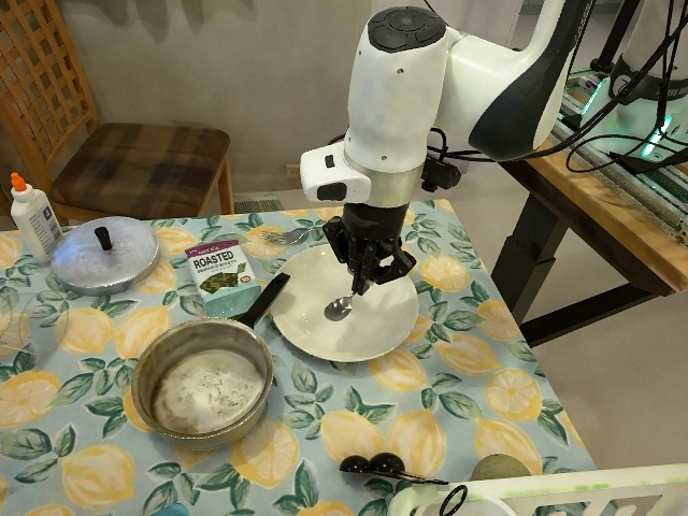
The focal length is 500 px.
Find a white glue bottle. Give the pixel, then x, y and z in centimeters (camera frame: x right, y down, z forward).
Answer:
(37, 213), at (-44.0, -6.4, 71.1)

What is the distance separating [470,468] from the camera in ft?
1.938

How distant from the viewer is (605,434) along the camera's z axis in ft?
4.727

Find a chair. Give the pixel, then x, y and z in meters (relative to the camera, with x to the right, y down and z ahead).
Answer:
(158, 165), at (-0.537, -0.269, 1.434)

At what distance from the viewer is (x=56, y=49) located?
1365 millimetres

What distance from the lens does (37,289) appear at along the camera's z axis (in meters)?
0.721

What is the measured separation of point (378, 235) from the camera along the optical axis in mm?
563

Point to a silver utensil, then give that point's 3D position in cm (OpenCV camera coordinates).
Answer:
(334,307), at (-1.2, 6.7, 66.1)

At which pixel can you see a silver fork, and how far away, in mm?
(288, 240), 832 mm

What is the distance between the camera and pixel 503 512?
0.458m

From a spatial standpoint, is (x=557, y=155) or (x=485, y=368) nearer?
(x=485, y=368)

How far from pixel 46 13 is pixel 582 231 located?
4.749 ft

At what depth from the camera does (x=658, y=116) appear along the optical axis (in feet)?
2.408

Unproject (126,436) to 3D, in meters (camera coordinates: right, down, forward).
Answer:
(-0.256, 0.211, 0.583)

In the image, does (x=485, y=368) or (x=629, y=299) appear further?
(x=629, y=299)

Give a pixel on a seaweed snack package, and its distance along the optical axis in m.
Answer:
(219,270), 0.723 m

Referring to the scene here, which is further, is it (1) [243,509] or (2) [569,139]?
(2) [569,139]

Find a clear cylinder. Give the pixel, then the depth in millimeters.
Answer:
[52,307], 673 millimeters

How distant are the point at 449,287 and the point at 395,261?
0.746ft

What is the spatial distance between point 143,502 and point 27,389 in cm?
21.7

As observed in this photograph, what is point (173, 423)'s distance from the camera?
1.957 ft

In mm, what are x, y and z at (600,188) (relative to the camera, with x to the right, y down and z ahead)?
(454, -123, 878)

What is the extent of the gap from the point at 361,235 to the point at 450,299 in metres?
0.269
